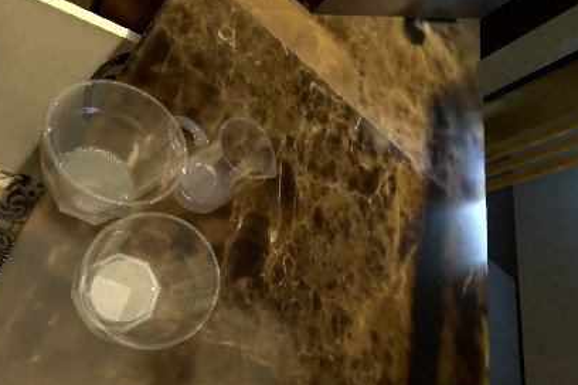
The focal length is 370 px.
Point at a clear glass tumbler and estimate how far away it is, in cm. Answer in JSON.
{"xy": [106, 138], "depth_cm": 26.6}
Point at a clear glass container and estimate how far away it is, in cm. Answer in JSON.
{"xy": [203, 180], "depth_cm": 27.9}
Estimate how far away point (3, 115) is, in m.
0.755
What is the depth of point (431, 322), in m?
0.520
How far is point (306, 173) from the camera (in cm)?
42.9
